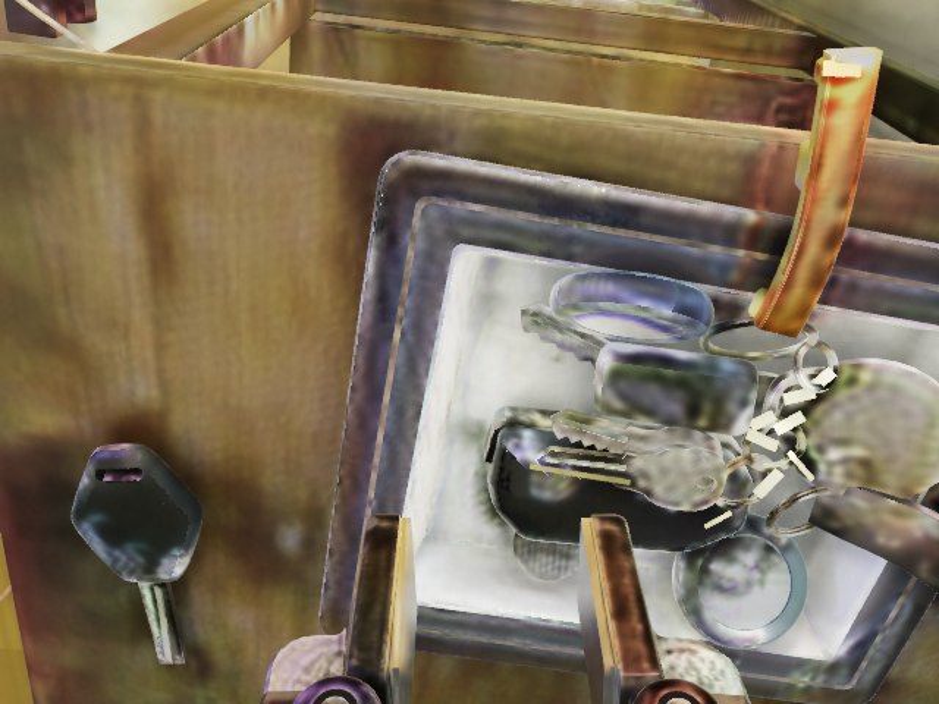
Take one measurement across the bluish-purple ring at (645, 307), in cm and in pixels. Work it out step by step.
Actual size ≈ 3.6 cm
Edges: (550, 296), (714, 316)
Apparent size = √((714 - 550)² + (316 - 296)²) = 165 px
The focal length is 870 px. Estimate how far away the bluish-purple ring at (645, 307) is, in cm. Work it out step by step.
Distance from the camera = focal length × actual size / apparent size = 870 × 3.6 / 165 = 19.0 cm
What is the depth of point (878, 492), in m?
0.221
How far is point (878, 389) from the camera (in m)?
0.208
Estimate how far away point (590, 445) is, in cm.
22.3
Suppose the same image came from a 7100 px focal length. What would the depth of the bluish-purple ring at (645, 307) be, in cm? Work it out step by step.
Distance from the camera = focal length × actual size / apparent size = 7100 × 3.6 / 165 = 154.9 cm
